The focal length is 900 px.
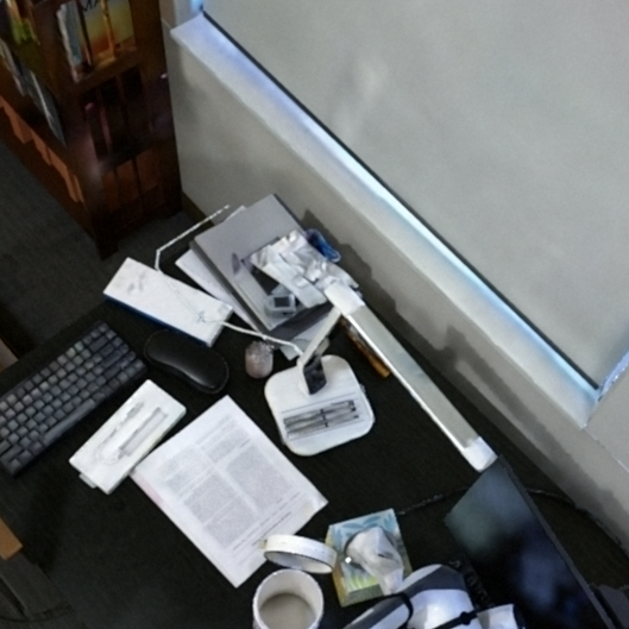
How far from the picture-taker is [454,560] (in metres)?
1.54

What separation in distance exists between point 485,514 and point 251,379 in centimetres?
56.8

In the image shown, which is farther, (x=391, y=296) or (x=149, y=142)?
(x=149, y=142)

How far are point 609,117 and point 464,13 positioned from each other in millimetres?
291

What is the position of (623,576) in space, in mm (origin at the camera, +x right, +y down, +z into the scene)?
(562, 475, 1583)

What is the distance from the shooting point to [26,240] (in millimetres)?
2703

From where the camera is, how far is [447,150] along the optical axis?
164.1 cm

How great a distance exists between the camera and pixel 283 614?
1515mm

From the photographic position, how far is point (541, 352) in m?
1.74

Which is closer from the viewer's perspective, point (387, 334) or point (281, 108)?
point (387, 334)

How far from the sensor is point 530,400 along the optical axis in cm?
178.3

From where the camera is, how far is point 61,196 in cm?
268.2

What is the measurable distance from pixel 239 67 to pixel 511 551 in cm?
125.6

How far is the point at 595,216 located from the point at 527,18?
33.0 cm

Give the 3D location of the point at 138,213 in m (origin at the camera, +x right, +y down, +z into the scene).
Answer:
(-0.515, -0.295, 2.672)

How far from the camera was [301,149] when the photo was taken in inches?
76.68

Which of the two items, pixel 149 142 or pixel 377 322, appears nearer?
pixel 377 322

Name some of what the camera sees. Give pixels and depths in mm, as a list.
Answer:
- black glasses case (164, 357): 1696 mm
- white box (129, 441): 1656 mm
- white printed paper (202, 484): 1624 mm
- flat white carton (149, 283): 1794 mm
- white desk lamp (329, 371): 1738 mm
- grey rectangular slab (270, 218): 1864 mm
